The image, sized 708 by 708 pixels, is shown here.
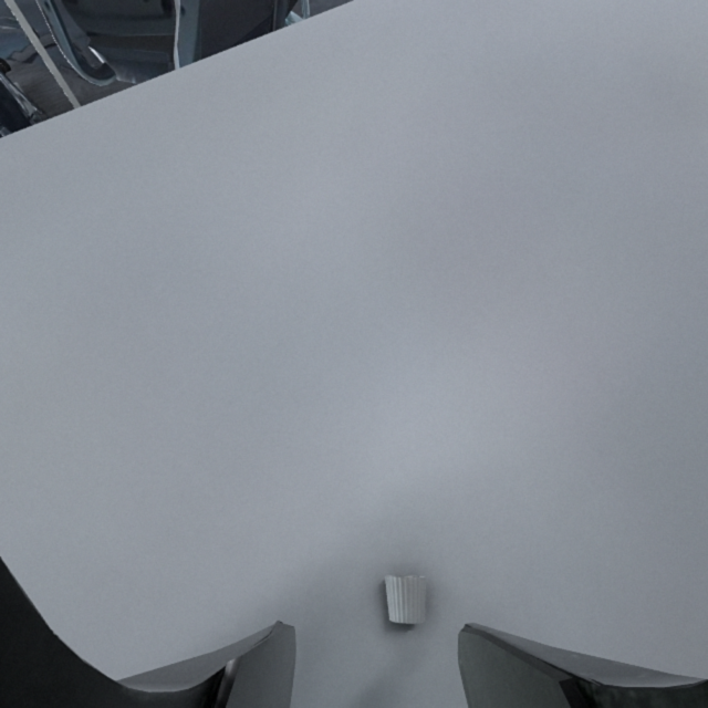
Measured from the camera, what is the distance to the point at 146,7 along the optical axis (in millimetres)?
763

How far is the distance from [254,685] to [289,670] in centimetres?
3.8

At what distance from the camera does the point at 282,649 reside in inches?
3.36

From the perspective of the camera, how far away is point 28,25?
1208mm

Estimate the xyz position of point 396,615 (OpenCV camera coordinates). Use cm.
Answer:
(1.7, 10.3, 14.9)

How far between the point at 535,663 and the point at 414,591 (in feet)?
0.335

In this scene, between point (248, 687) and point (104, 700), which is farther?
point (248, 687)

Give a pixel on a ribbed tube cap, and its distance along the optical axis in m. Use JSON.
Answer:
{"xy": [401, 593], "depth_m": 0.150}

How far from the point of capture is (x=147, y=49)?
33.99 inches

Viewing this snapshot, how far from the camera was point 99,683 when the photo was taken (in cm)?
3.0

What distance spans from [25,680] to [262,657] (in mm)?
56

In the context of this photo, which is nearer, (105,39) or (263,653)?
(263,653)

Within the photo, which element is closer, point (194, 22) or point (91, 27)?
point (194, 22)

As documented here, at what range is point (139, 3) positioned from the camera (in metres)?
0.763

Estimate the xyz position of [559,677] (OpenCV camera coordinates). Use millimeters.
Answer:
(29, 45, 53)

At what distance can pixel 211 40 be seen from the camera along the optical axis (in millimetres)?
871

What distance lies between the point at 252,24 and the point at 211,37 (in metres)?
0.103

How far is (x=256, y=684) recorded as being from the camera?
64 millimetres
